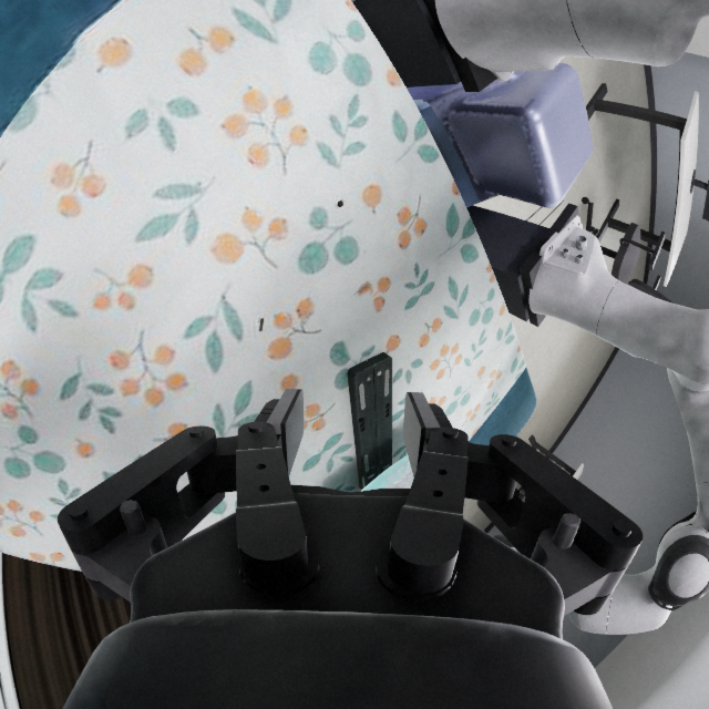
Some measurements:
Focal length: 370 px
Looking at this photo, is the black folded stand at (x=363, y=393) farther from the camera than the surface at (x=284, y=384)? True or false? true
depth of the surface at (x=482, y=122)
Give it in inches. about 18.2 in
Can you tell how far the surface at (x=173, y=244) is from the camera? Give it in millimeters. about 259 mm
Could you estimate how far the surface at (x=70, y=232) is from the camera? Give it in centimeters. about 20.3 cm
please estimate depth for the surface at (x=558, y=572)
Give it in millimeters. about 61 mm
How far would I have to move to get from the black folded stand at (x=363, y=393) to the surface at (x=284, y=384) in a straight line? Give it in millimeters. about 112 mm
